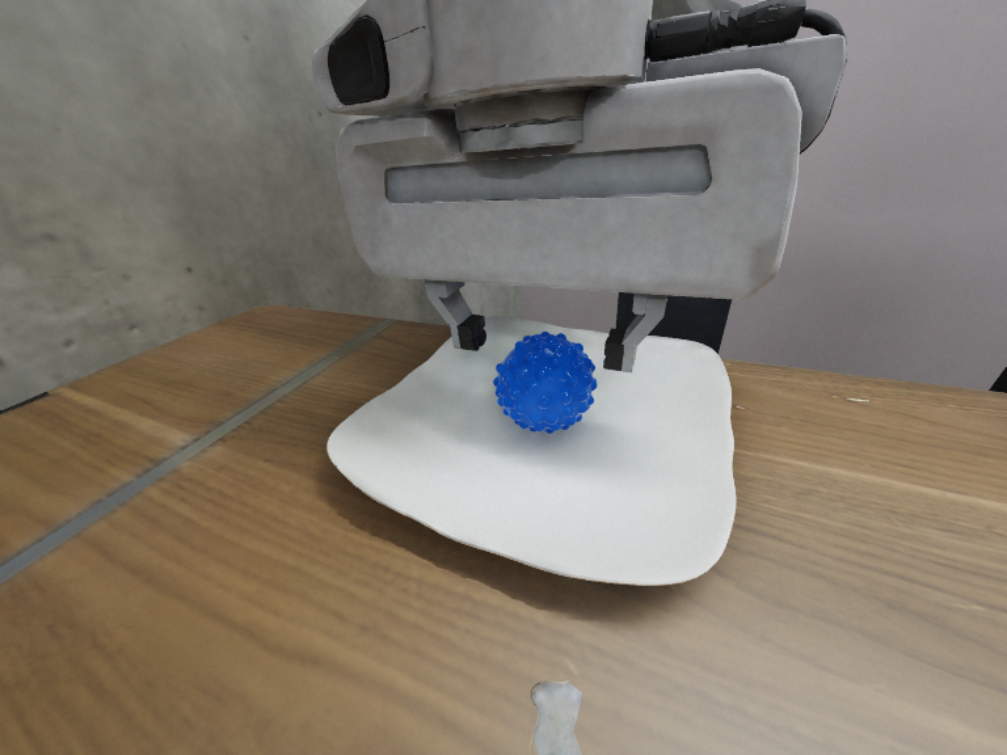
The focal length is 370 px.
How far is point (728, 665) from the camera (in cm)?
13.0
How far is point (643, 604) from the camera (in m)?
0.15
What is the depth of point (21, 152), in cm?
31.1
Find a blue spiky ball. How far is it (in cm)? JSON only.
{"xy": [540, 389], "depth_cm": 20.3}
